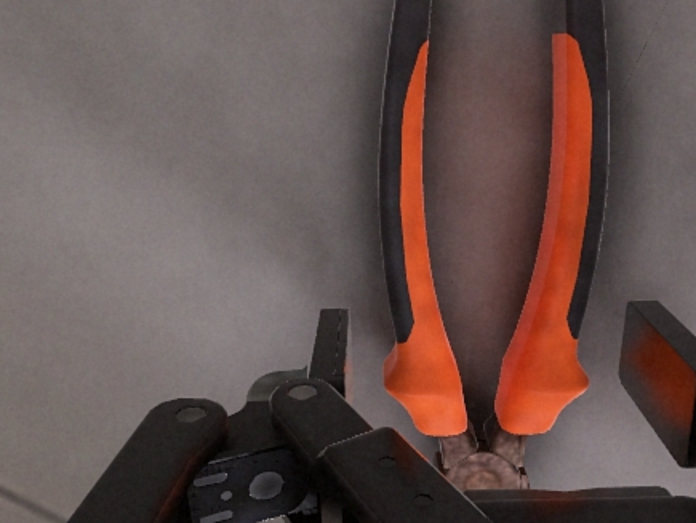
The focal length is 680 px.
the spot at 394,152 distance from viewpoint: 0.147 m
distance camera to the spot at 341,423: 0.107 m
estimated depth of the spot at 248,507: 0.114 m
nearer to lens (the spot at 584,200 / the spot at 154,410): The spot at 154,410
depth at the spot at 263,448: 0.112 m
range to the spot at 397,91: 0.143 m
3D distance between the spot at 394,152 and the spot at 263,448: 0.069 m
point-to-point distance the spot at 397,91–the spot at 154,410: 0.080 m
